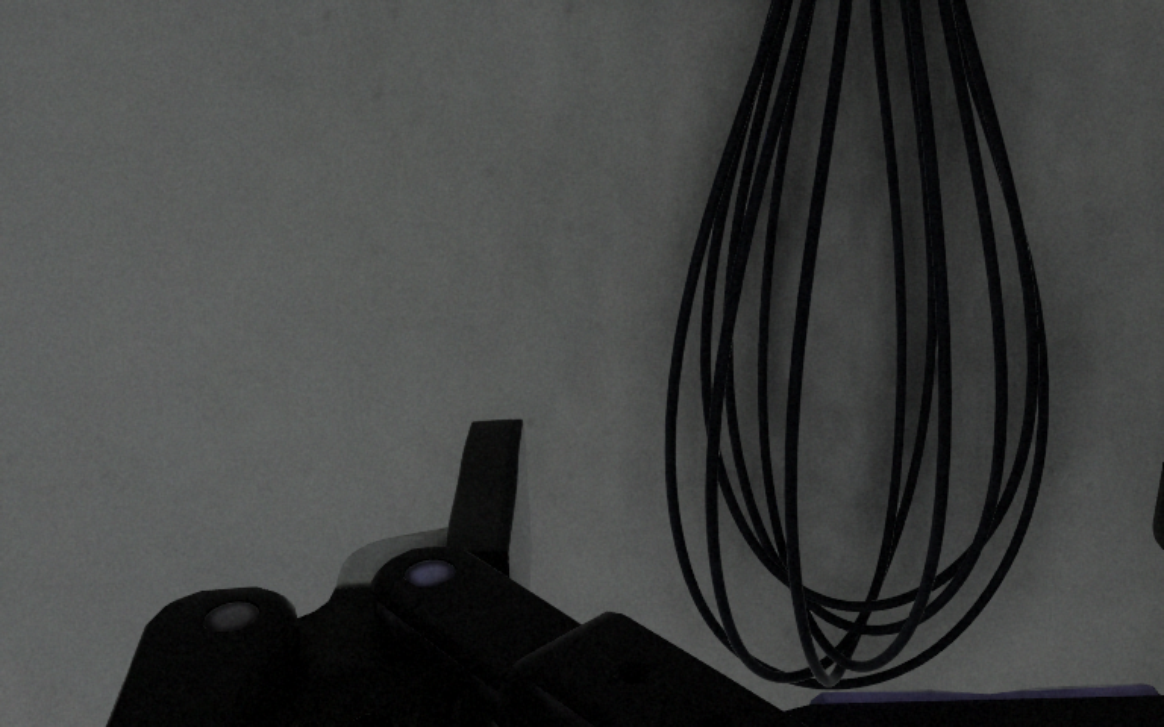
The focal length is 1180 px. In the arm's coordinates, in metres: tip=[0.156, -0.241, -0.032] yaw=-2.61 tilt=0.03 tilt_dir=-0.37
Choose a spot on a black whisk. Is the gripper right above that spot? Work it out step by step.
Black whisk: at (773, 35)
Going straight down, the gripper lands at: (783, 330)
Gap right in the picture ≈ -0.006 m
Gap up in the picture ≈ 0.055 m
Picture right, in the arm's axes = (cos(yaw), sin(yaw)) = (cos(-2.61), sin(-2.61)) = (-0.862, -0.507)
Picture up, in the arm's axes = (-sin(yaw), cos(yaw)) = (0.507, -0.862)
Move = gap right * picture right + gap up * picture up = -0.006 * (-0.862, -0.507) + 0.055 * (0.507, -0.862) = (0.033, -0.044) m
Goal = tip + move = (0.156, -0.241) + (0.033, -0.044) = (0.189, -0.285) m
Length of the move = sqrt(0.033^2 + (-0.044)^2) = 0.055 m
Lined up (within 0.02 m)? 0.055 >= 0.02, so no
